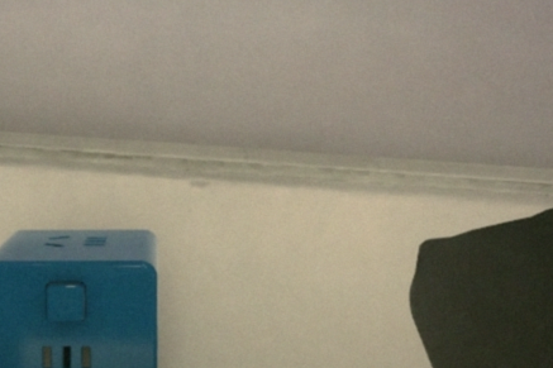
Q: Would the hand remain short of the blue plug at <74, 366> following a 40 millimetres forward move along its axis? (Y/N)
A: Y.
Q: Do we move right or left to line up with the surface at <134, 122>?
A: Left.
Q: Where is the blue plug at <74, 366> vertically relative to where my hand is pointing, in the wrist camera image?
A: Down 120 millimetres.
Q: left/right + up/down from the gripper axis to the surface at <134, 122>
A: Left 16 millimetres, down 136 millimetres.
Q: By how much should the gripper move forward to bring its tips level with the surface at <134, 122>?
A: 287 millimetres.
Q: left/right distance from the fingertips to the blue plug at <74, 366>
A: Left 28 millimetres.
